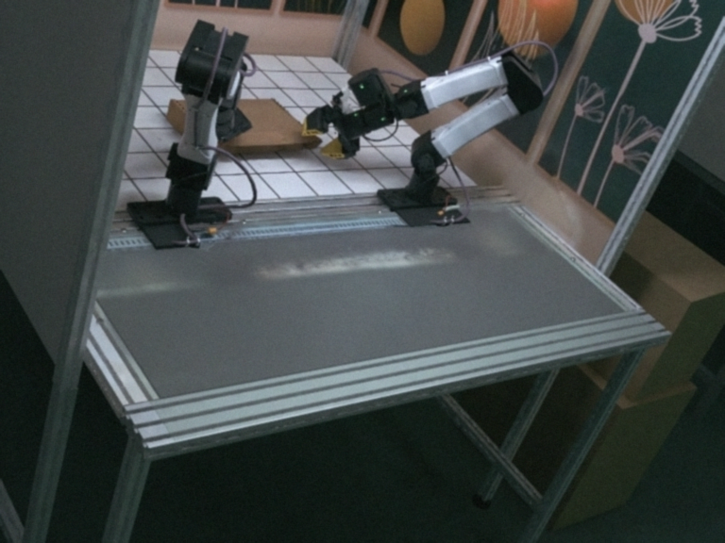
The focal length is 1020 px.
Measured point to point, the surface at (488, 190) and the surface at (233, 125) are 72 cm apart.
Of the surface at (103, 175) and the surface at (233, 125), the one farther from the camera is the surface at (233, 125).
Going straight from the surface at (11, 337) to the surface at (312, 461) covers 87 cm.
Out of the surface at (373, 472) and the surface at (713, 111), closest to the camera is the surface at (373, 472).
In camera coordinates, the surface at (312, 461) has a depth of 268 cm.
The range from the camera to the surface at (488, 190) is 252 cm.
